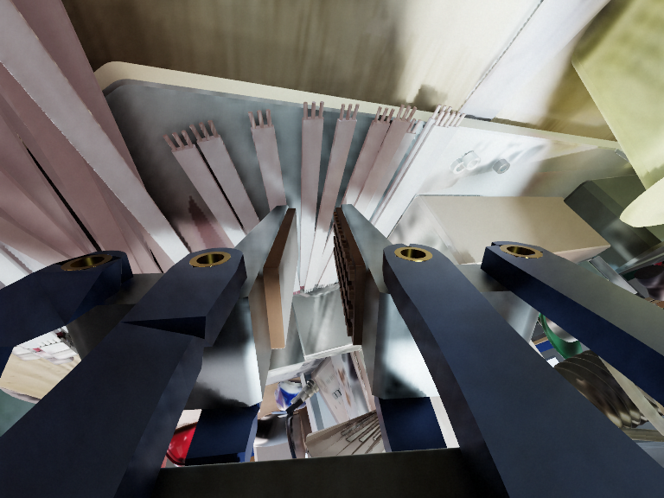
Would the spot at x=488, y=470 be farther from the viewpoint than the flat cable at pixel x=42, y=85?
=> Nope.
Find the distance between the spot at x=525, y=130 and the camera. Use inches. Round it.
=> Approx. 5in.
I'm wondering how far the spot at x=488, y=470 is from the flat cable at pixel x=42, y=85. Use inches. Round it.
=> Approx. 3in.
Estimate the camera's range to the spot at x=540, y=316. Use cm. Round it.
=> Approx. 26cm.
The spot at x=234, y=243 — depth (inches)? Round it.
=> Approx. 4in.
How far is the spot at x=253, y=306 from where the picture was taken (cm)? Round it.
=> Approx. 4cm.
